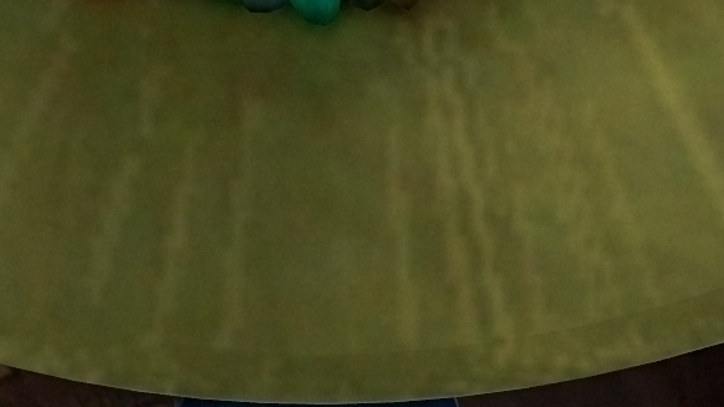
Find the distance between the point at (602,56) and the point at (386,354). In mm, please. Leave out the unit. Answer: 39
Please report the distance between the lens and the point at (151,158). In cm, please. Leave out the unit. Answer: 11.0
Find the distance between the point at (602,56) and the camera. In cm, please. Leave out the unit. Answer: 11.7
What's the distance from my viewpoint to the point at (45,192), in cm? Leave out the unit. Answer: 10.4
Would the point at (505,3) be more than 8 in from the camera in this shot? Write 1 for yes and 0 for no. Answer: 0
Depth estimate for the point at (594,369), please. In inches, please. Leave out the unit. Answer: 3.9
